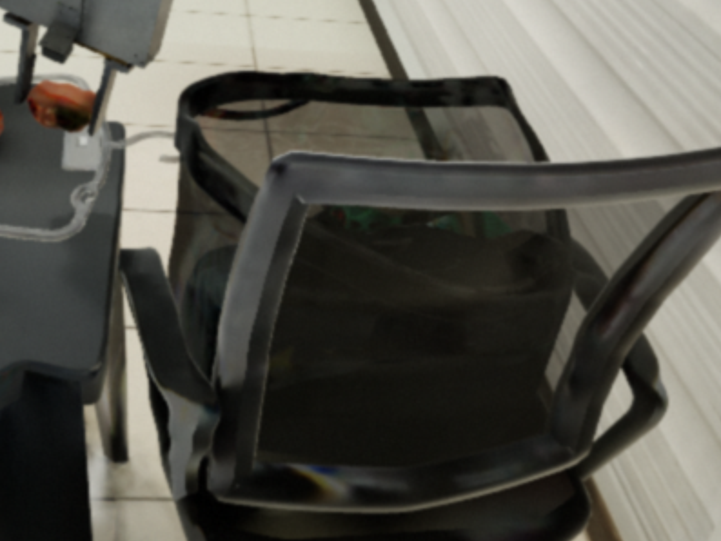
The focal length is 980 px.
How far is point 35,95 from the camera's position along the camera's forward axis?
0.98 metres

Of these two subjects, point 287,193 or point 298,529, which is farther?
point 298,529

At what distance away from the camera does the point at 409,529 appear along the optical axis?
1.04 metres

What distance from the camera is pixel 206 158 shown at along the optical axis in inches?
36.44

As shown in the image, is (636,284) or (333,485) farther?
(333,485)

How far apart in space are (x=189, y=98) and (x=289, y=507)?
468 millimetres

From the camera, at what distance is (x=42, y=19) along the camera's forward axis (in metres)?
0.91

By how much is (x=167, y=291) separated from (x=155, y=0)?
0.976 feet

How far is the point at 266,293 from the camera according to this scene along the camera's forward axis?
791 millimetres

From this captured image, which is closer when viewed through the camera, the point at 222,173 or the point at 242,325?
the point at 242,325

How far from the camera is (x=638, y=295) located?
93.1 centimetres

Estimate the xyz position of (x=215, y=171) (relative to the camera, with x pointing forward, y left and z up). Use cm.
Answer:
(92.2, 13.8, 9.4)

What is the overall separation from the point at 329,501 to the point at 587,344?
0.30m

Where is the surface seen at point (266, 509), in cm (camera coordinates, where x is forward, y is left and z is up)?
(102.5, 10.0, -25.2)

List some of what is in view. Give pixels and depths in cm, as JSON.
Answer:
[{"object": "orange-brown folded garment", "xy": [44, 97], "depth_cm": 97.5}, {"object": "black office chair", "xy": [422, 302], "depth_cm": 86.5}]

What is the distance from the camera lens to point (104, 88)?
95.3 cm

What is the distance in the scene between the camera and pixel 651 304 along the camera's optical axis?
94.9 centimetres

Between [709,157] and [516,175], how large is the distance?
0.526ft
